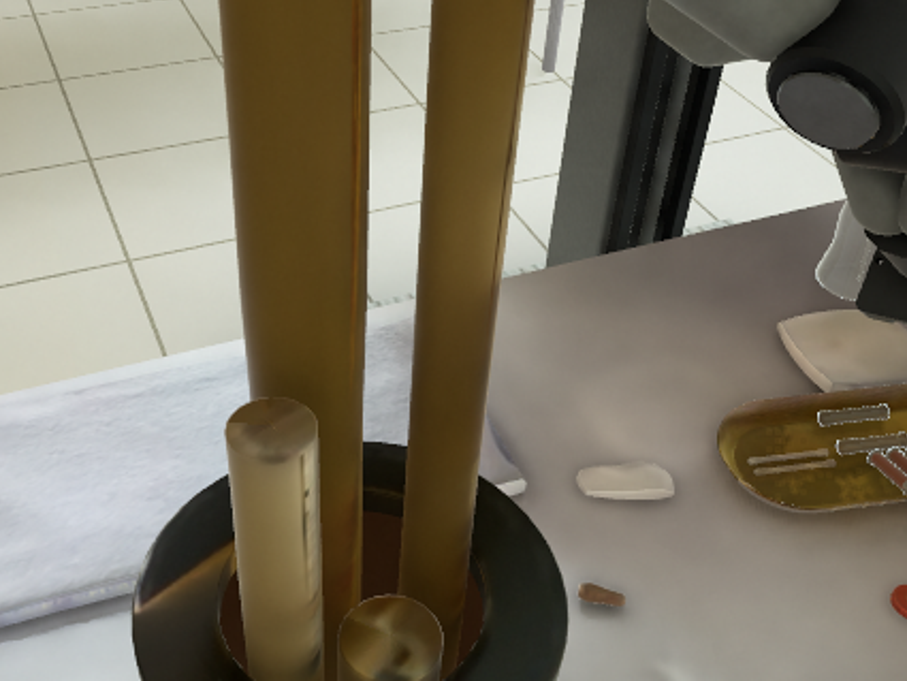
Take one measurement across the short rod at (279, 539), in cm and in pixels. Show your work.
Real size ≈ 2.5 cm
Edges: (234, 541), (319, 538)
Apparent size = √((319 − 234)² + (541 − 538)²) = 85 px
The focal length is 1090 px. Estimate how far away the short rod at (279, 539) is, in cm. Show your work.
Depth = focal length × real size ÷ apparent size = 1090 × 2.5 ÷ 85 = 32.1 cm
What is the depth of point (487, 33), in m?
0.253
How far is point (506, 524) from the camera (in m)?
0.418
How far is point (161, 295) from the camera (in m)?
2.118
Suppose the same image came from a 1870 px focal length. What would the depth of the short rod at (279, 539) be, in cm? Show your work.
Depth = focal length × real size ÷ apparent size = 1870 × 2.5 ÷ 85 = 55.0 cm
